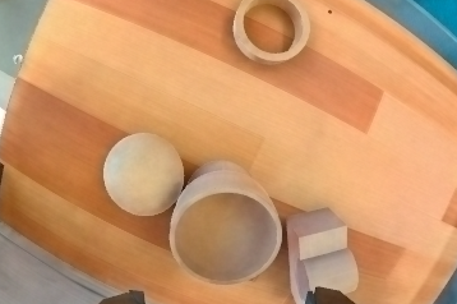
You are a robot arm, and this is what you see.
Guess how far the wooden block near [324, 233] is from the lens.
I'd say 0.137 m.
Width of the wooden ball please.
I'd put it at 0.039 m.
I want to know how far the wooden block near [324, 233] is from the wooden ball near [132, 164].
Just about 0.105 m.
